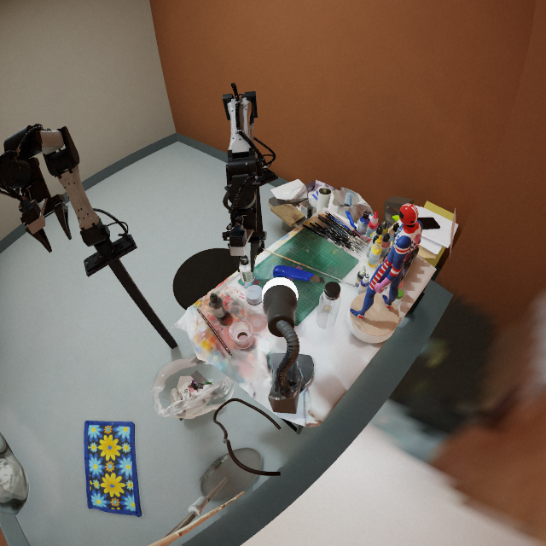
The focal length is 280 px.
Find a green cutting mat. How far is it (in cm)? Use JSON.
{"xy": [316, 257], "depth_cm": 83.9}
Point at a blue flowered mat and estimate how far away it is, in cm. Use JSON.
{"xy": [105, 473], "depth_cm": 97.0}
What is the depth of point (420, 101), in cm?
104.9
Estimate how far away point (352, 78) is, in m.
1.226
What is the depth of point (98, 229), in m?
0.753
